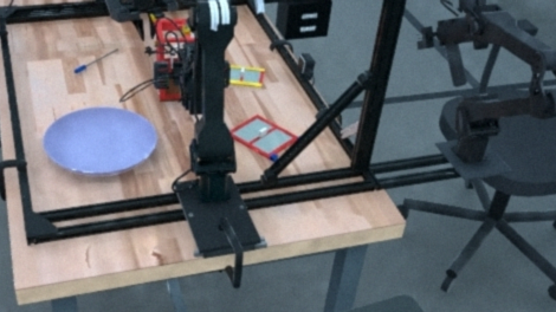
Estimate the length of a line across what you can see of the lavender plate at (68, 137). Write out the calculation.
Actual size ≈ 25.5 cm
Edges: (42, 141), (157, 141)
Size in the image = 157 - 42 = 115 px
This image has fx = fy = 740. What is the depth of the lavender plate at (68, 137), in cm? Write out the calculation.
Distance = focal length × actual size / size in the image = 740 × 25.5 / 115 = 164.1 cm
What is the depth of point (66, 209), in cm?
149.8
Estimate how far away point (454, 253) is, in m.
2.588
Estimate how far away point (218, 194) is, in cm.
151.2
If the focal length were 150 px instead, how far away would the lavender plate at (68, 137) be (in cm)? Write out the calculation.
Distance = focal length × actual size / size in the image = 150 × 25.5 / 115 = 33.3 cm
